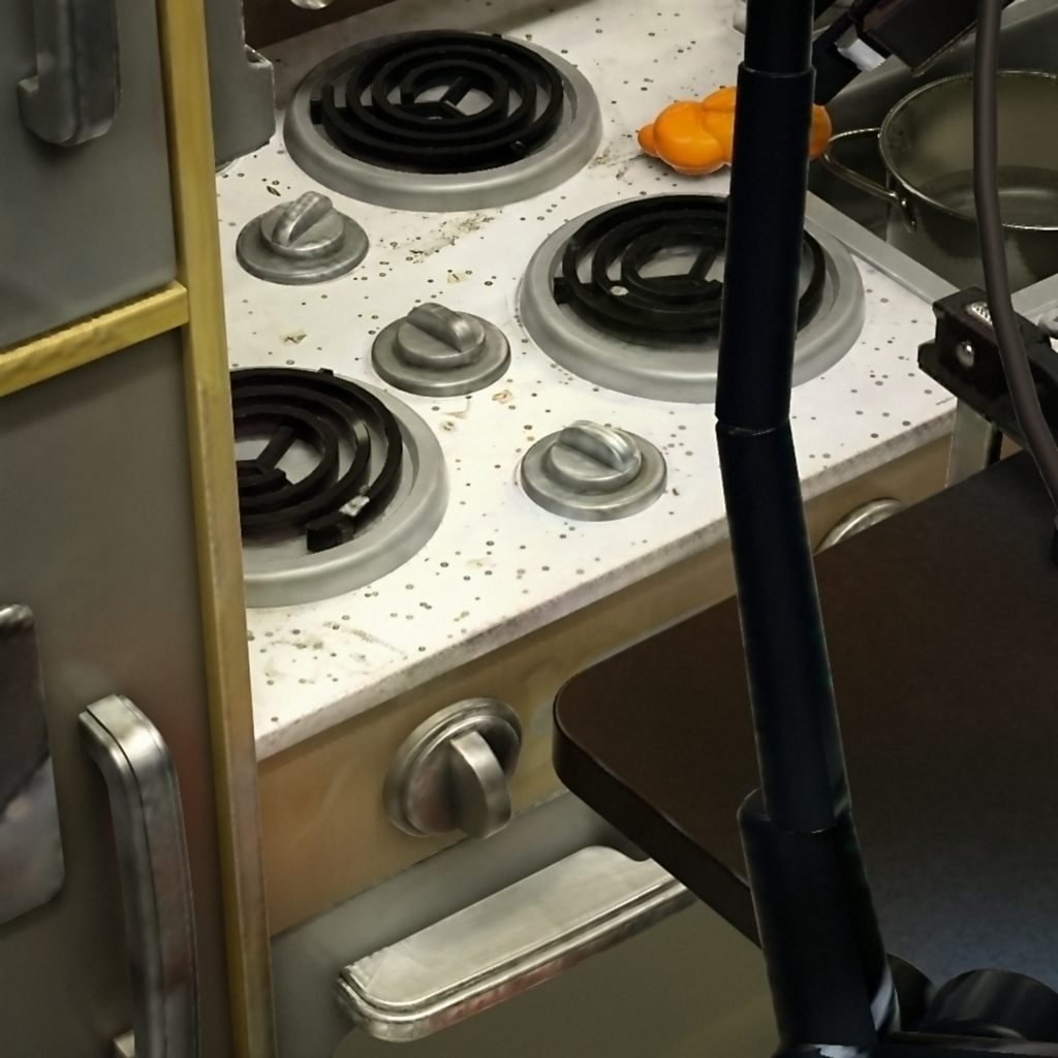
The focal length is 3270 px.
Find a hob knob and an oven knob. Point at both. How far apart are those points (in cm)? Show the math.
Hob knob: pixel (616, 453), depth ≈ 117.6 cm
Oven knob: pixel (471, 765), depth ≈ 112.5 cm
Difference in the image plane ≈ 12.0 cm
Depth difference = 117.6 - 112.5 = 5.1 cm
Distance = sqrt(difference in the image plane^2 + depth difference^2) = sqrt(12.0^2 + 5.1^2) = 13.0 cm
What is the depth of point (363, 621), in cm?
113.0
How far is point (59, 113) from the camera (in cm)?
87.3
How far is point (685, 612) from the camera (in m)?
1.20
